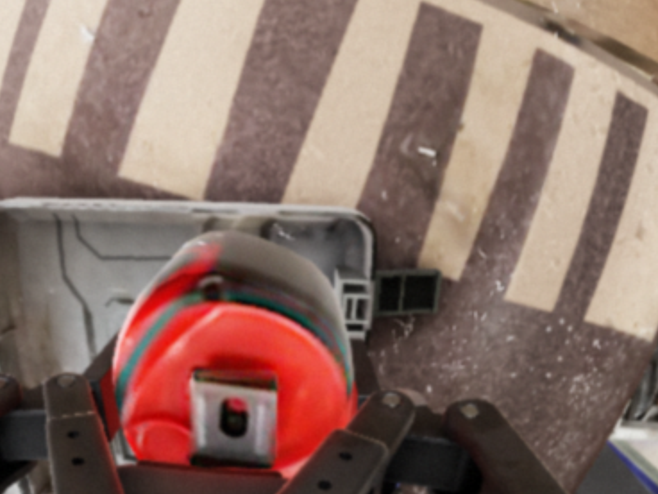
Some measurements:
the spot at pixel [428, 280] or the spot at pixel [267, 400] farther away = The spot at pixel [428, 280].
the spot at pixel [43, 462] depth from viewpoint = 0.279 meters.
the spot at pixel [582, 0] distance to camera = 0.242 meters.
